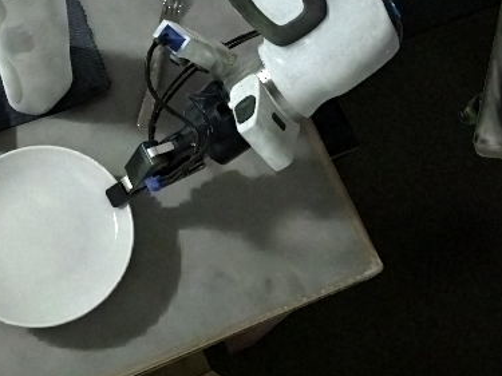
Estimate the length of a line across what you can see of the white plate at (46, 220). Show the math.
Physical size ~ 19.5 cm
Opposite edges: (39, 145), (39, 327)
Apparent size = 327 - 145 = 182 px
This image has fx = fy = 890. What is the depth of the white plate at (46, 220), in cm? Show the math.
Distance = focal length * physical size / apparent size = 890 * 19.5 / 182 = 95.4 cm
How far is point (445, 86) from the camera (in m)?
1.973
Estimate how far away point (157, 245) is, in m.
1.015
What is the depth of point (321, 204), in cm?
105.1
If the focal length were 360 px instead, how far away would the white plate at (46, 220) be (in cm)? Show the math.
Distance = focal length * physical size / apparent size = 360 * 19.5 / 182 = 38.6 cm
